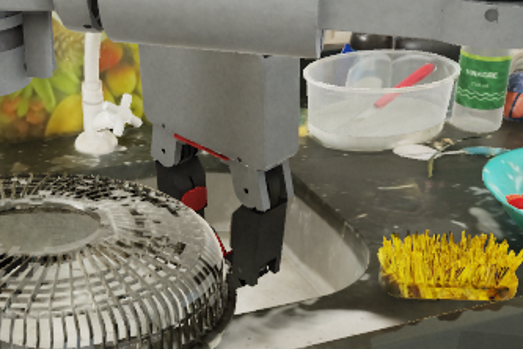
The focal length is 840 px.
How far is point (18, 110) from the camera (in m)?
1.058
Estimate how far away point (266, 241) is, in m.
0.807
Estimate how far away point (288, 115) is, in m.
0.743
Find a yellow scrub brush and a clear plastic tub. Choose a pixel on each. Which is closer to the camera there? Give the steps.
Yellow scrub brush: at (445, 269), depth ≈ 73.1 cm
Clear plastic tub: at (380, 117), depth ≈ 102.6 cm
Compare the depths: 73.1 < 102.6
Answer: yellow scrub brush
